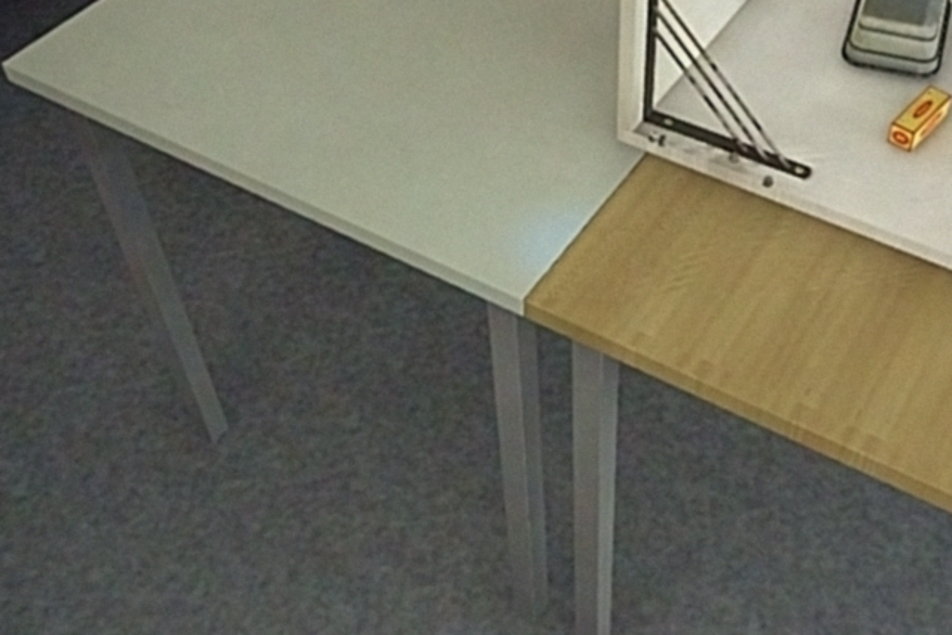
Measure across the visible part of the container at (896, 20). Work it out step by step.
True size: about 11.0 cm
Opposite edges: (854, 4), (948, 22)
Size in pixels = sqrt((948 - 854)^2 + (22 - 4)^2) = 96 px
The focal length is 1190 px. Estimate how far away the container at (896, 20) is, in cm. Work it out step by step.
Depth = focal length * true size / size in pixels = 1190 * 11.0 / 96 = 136.4 cm
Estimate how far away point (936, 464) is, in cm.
100.1
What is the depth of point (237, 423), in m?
1.909
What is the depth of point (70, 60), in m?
1.356
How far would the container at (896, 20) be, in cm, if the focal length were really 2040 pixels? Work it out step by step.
Depth = focal length * true size / size in pixels = 2040 * 11.0 / 96 = 233.8 cm
